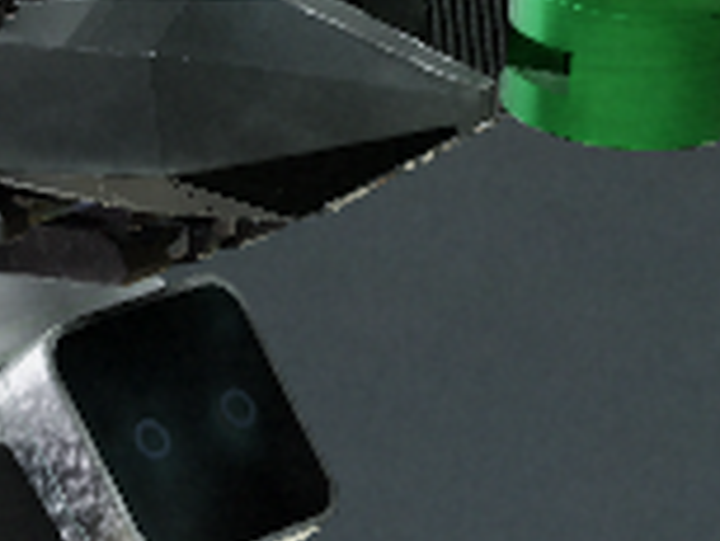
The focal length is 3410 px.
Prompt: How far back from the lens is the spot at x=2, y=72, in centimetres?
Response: 43.9 centimeters

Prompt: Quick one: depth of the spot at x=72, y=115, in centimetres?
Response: 43.1 centimeters

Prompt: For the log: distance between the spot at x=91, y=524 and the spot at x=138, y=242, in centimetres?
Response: 4.1 centimeters

